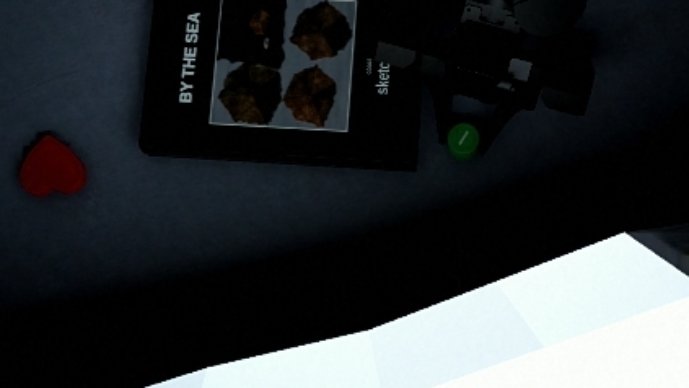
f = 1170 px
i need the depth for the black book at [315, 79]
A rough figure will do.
105 cm
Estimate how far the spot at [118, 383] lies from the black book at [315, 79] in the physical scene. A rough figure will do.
32 cm
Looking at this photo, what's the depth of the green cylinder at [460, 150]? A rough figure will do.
103 cm
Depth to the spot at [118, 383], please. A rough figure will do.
103 cm
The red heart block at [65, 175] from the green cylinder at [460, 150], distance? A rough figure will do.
36 cm
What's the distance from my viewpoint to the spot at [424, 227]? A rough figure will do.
104 cm
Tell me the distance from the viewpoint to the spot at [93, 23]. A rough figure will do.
111 cm
